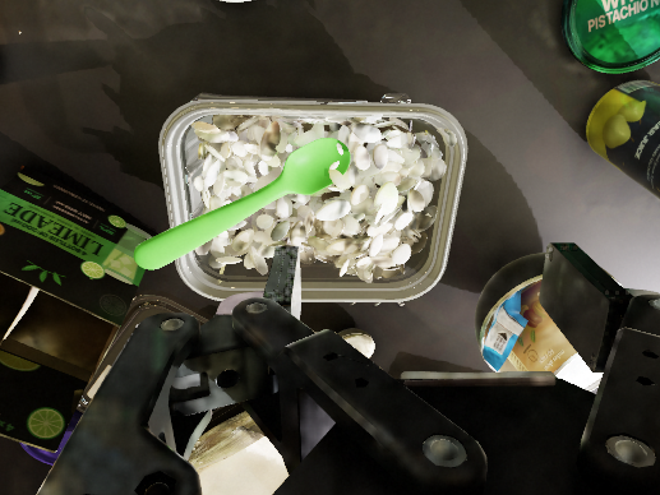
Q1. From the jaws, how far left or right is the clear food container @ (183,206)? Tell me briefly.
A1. Roughly 12.1 centimeters left for the clear food container @ (183,206).

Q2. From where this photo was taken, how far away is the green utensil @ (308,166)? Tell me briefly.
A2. Roughly 33.6 centimeters from the viewpoint.

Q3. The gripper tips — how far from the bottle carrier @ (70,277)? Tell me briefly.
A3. Roughly 23.6 centimeters.

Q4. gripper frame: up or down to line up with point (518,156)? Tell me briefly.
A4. It's down in the gripper's frame.

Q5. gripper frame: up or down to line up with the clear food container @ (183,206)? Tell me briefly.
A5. Move the gripper down.

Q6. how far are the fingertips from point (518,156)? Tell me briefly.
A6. 25.5 centimeters away.

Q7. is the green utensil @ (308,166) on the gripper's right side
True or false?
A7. false

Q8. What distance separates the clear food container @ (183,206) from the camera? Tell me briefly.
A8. 32.8 centimeters, roughly.

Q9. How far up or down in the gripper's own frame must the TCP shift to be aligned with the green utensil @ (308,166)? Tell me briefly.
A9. Go 1.4 centimeters down.

